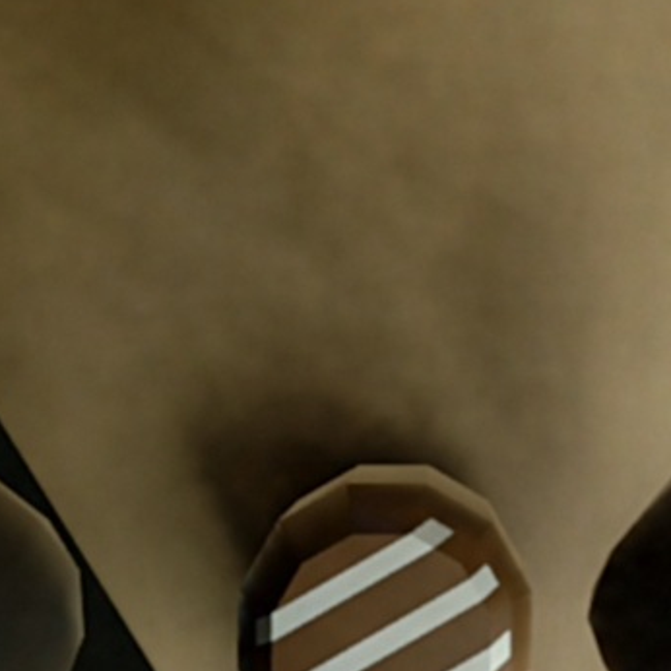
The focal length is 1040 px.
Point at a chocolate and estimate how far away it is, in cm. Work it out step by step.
Pixel: (381, 627)
Edges: (239, 593), (531, 593)
Size in pixels = 531 − 239 = 292 px
True size ≈ 2.7 cm
Depth = focal length × true size ÷ size in pixels = 1040 × 2.7 ÷ 292 = 9.6 cm
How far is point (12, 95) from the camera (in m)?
0.12
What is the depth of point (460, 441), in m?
0.11
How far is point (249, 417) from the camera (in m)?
0.11
